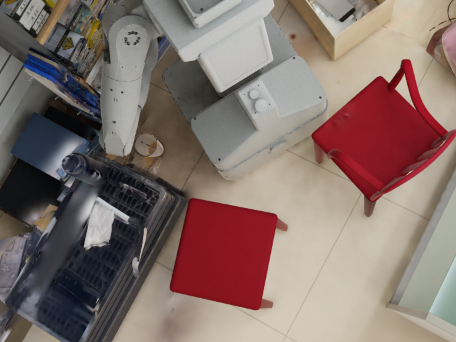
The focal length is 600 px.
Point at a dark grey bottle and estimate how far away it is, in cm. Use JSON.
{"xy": [94, 173], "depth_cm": 208.2}
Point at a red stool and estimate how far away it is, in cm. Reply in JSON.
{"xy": [209, 268], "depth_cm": 209.2}
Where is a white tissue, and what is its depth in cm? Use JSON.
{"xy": [97, 228], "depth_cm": 216.4}
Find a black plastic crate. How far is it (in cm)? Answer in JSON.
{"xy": [79, 326], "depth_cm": 210.9}
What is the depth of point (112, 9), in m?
1.60
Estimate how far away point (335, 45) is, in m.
2.38
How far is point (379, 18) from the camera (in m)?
2.42
